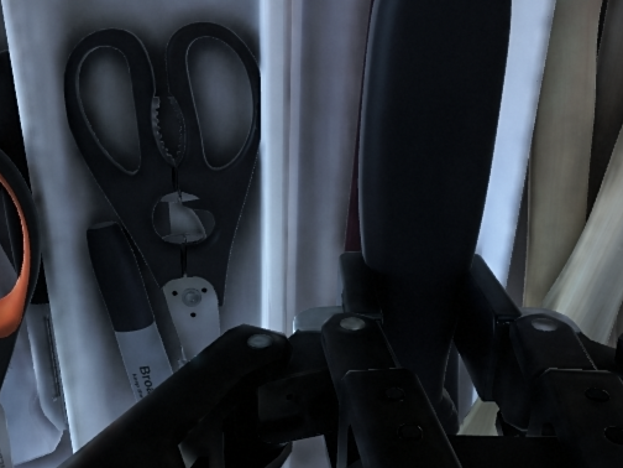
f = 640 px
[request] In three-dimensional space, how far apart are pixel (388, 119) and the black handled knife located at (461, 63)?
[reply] 0.018 meters.
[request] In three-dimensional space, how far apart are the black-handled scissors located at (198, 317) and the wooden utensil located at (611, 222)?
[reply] 0.184 meters.
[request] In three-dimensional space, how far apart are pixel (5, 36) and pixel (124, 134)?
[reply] 0.062 meters.
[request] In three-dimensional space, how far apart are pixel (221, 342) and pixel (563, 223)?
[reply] 0.199 meters.
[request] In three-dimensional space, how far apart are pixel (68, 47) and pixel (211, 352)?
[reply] 0.200 meters.
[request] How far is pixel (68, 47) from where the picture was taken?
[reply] 0.268 meters.
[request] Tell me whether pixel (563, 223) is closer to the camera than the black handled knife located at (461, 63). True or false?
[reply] False.
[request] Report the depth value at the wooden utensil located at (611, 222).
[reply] 0.267 meters.
